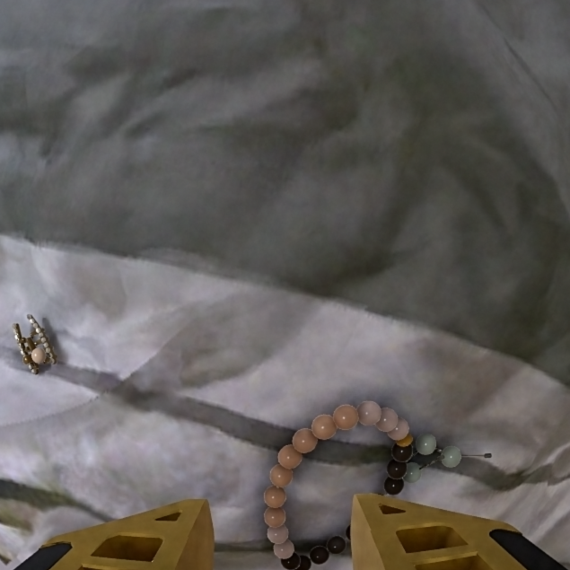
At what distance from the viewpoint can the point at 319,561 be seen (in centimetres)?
14.0

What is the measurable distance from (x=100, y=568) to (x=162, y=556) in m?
0.01

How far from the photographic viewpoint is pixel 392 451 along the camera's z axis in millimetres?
139

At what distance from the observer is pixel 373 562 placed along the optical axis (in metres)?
0.06

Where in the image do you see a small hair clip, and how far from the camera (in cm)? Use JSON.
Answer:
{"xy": [38, 358], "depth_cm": 13.4}

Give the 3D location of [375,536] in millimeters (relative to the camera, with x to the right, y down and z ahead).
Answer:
(16, 41, 59)

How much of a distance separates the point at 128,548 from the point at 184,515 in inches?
0.52

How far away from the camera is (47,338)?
0.14 meters

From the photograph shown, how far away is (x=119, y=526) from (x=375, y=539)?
46 mm

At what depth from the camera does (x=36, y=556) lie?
4.8cm

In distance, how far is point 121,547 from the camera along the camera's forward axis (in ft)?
0.20

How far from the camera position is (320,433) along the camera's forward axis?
12.5 centimetres

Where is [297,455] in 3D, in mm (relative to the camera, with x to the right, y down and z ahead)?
(4, 56, 130)

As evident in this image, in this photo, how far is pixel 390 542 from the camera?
0.185 ft
